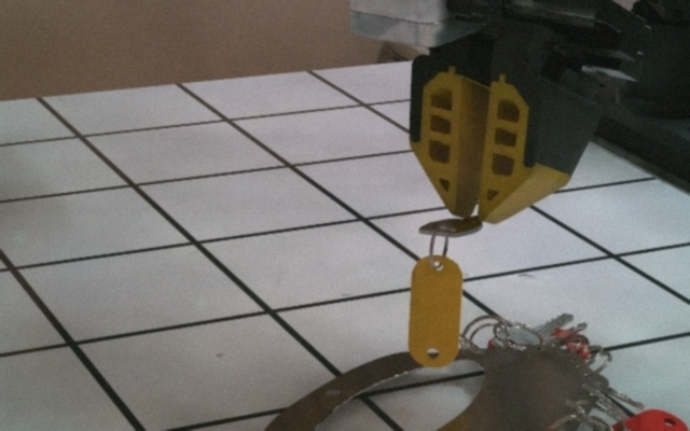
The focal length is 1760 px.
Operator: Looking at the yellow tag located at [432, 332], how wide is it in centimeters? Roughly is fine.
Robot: 2cm.
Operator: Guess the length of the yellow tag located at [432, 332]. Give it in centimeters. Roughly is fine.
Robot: 5cm.
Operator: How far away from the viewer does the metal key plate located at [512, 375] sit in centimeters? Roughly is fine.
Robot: 77cm.
